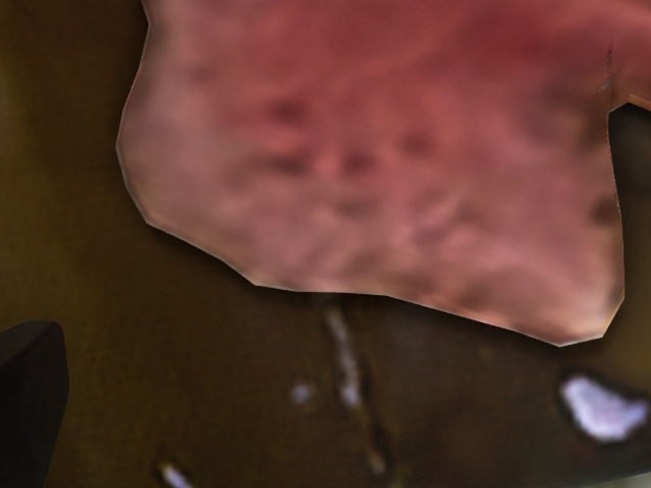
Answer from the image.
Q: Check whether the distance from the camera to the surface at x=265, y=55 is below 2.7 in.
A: no
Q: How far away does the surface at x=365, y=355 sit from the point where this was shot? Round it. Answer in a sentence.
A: In this image, the depth of the surface at x=365, y=355 is roughly 6 in.
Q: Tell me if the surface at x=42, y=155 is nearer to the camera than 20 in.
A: yes
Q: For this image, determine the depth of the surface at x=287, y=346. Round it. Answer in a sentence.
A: Measured from the camera, the surface at x=287, y=346 is 6 in away.
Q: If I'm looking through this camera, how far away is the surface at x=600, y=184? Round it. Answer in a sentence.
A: Measured from the camera, the surface at x=600, y=184 is 6 in away.
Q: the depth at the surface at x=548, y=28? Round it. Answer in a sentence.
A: The camera's distance to the surface at x=548, y=28 comes out to 5 in.
